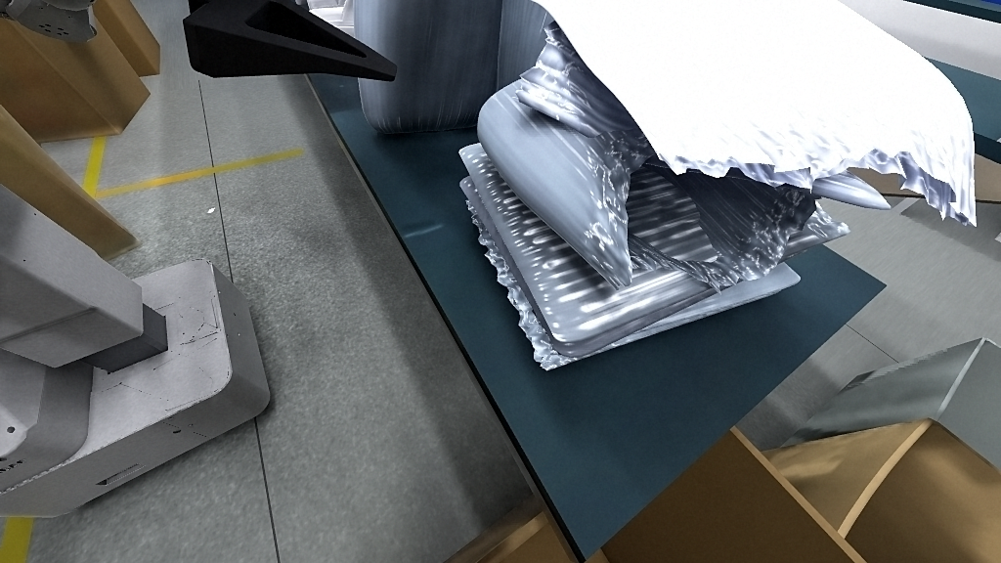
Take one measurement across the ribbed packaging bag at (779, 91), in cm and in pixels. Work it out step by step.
True size ≈ 20.6 cm
Edges: (579, 56), (972, 125)
Size in pixels = √((972 − 579)² + (125 − 56)²) = 399 px
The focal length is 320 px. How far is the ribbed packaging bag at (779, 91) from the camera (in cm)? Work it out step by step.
Depth = focal length × true size / size in pixels = 320 × 20.6 / 399 = 16.5 cm
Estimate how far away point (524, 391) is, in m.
0.26
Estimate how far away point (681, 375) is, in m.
0.28
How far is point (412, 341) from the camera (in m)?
1.14
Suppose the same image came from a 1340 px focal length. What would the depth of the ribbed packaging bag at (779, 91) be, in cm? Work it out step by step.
Depth = focal length × true size / size in pixels = 1340 × 20.6 / 399 = 69.2 cm
